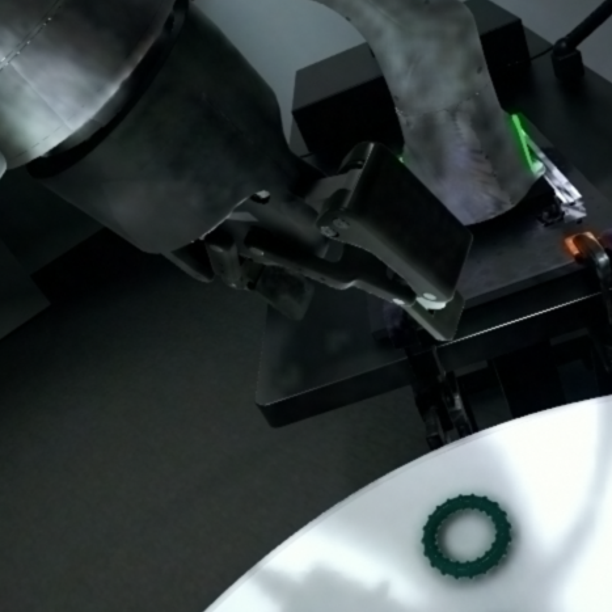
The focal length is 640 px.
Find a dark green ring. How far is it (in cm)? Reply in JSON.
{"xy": [468, 570], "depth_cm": 41.9}
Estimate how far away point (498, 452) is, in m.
0.501
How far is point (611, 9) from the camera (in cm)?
100.9
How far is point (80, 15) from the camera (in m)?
0.155
